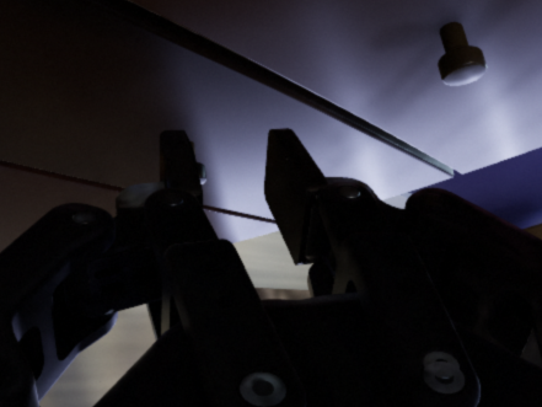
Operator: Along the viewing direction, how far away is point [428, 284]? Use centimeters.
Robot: 9.8
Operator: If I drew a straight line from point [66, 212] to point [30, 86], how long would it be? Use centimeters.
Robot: 8.3
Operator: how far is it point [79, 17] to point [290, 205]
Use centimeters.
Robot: 7.3
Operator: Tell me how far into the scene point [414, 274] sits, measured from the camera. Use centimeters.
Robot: 10.1
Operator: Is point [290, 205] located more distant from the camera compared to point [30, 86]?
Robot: No
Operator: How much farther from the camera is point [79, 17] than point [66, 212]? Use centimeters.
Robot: 3.2
